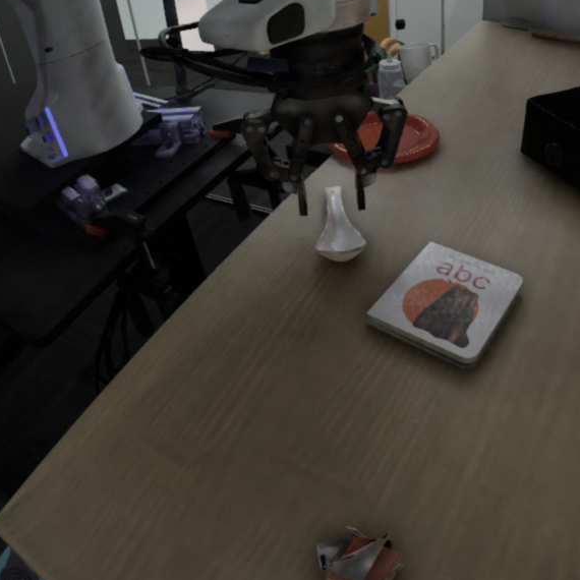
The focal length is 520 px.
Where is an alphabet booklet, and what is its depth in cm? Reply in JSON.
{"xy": [456, 295], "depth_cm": 40.3}
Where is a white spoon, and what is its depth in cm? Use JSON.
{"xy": [346, 237], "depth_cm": 47.8}
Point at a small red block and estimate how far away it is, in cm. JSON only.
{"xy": [367, 563], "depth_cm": 23.9}
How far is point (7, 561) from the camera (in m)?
0.403
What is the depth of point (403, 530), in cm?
28.1
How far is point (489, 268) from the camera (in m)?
0.423
